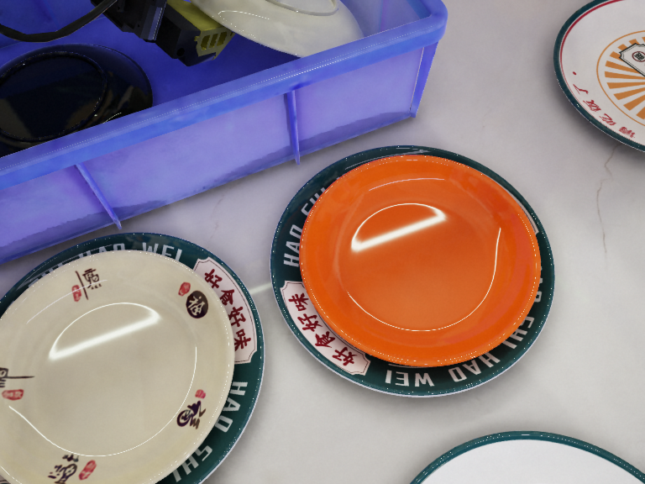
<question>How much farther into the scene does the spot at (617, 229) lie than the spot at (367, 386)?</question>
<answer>approx. 69 millimetres</answer>
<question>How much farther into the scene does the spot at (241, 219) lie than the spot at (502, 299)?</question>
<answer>approx. 57 millimetres</answer>
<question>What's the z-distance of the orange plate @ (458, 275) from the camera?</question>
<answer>approx. 391 millimetres</answer>
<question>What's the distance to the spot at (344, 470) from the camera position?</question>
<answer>approx. 347 millimetres</answer>
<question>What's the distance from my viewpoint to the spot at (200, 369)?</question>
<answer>approx. 365 millimetres</answer>
